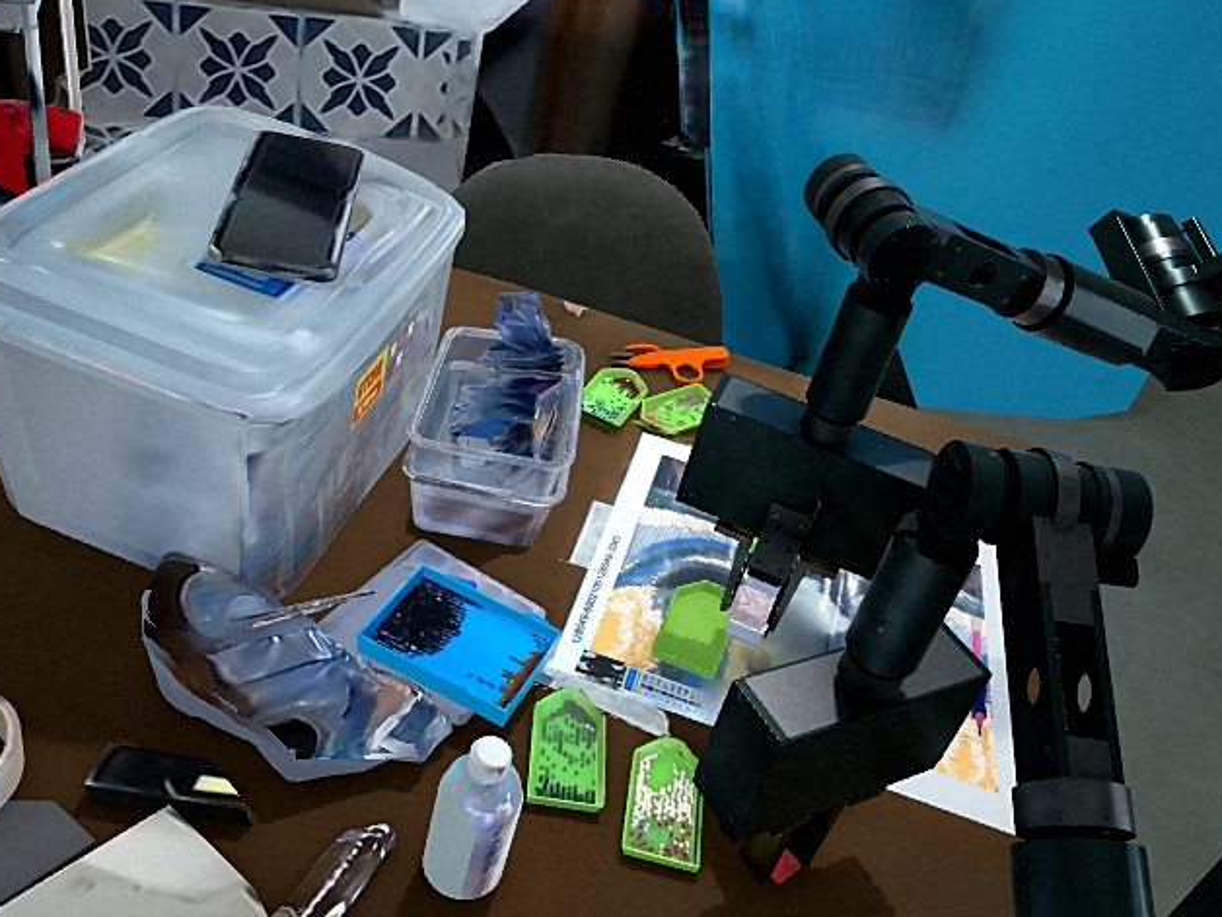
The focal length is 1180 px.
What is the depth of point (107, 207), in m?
0.781
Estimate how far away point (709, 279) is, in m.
1.548
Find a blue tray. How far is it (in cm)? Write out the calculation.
Position in the image: (442, 645)
Edge pixels: (387, 601), (536, 679)
Size in pixels = sqrt((536 - 387)^2 + (679 - 601)^2) = 168 px
True size: about 11.3 cm
Distance from the camera = focal length * true size / size in pixels = 1180 * 11.3 / 168 = 79.4 cm
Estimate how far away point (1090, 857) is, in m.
0.459
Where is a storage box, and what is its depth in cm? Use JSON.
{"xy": [158, 193], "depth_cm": 81.1}
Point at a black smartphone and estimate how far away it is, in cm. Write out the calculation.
Position in the image: (285, 207)
Edge pixels: (229, 192), (352, 218)
Size in pixels = sqrt((352 - 229)^2 + (218 - 192)^2) = 126 px
True size: about 8.4 cm
Distance from the camera = focal length * true size / size in pixels = 1180 * 8.4 / 126 = 78.7 cm
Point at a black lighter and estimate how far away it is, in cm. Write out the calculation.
Position in the image: (137, 775)
Edge pixels: (91, 771), (238, 794)
Size in pixels = sqrt((238 - 91)^2 + (794 - 771)^2) = 149 px
True size: about 8.1 cm
Distance from the camera = focal length * true size / size in pixels = 1180 * 8.1 / 149 = 64.1 cm
